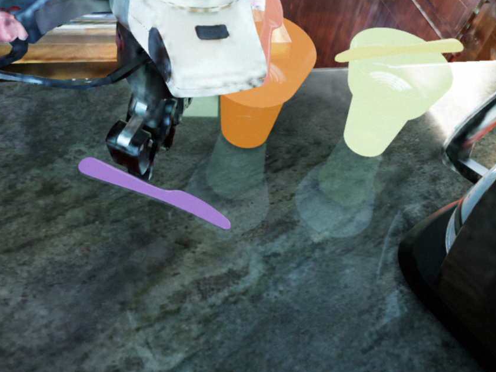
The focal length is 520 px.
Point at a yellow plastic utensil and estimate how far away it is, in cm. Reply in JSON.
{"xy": [446, 47], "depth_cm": 59.7}
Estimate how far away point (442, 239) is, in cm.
56.6
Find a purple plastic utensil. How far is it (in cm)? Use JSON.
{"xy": [203, 212], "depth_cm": 54.6}
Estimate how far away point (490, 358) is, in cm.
49.6
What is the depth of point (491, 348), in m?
0.488
